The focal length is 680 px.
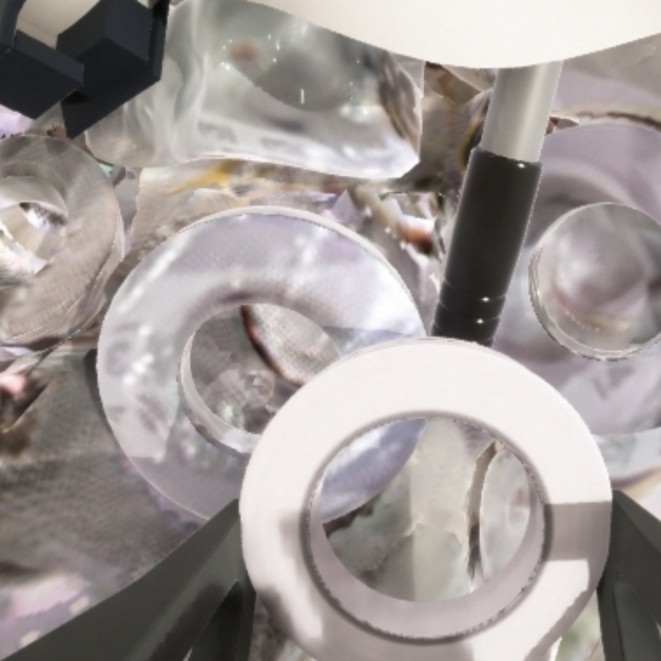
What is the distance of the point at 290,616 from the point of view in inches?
4.24

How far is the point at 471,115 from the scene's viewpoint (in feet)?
0.501

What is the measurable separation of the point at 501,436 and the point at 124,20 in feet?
0.363

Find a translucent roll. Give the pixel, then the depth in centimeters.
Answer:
(9, 182), 17.1 centimeters

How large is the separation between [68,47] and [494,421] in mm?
114

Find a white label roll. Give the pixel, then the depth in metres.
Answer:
[304, 557], 0.107 metres

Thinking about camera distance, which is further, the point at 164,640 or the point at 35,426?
the point at 35,426

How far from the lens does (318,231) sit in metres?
0.126

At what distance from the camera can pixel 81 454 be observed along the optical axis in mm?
143

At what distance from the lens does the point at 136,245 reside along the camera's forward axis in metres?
0.157

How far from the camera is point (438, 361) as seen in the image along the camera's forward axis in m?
0.102

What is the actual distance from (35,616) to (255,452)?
2.55 inches

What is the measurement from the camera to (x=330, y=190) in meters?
0.158

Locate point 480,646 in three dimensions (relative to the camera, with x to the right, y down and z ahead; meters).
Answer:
(0.025, 0.053, 0.104)

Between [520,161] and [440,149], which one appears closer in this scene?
[520,161]

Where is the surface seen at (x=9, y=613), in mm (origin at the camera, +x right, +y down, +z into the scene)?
(-66, 56, 119)

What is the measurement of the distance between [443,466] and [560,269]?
0.056 meters

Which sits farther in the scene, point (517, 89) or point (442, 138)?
point (442, 138)

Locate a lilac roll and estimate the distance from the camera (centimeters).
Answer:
(307, 253), 12.7 centimeters

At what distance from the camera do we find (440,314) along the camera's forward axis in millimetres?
141
